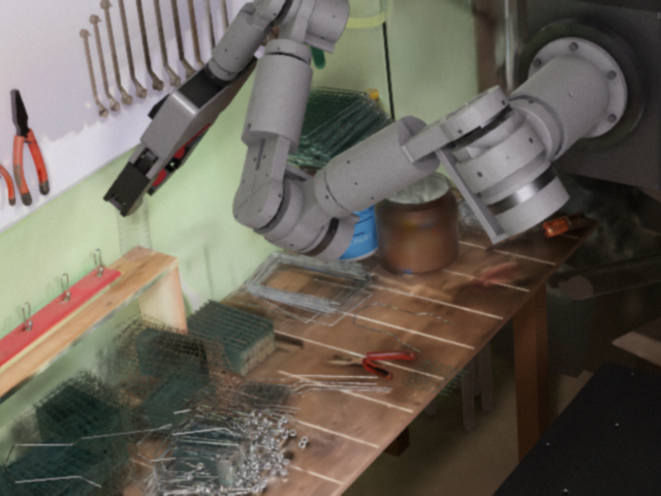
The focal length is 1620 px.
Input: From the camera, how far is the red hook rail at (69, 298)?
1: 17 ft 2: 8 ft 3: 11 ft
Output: 2: 8 ft
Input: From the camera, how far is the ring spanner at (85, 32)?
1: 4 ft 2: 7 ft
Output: 2: 7 ft
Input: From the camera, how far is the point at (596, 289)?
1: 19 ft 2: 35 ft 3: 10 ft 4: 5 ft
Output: 3: 10 ft
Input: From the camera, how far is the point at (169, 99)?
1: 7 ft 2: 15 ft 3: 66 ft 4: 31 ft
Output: 1: 7 ft
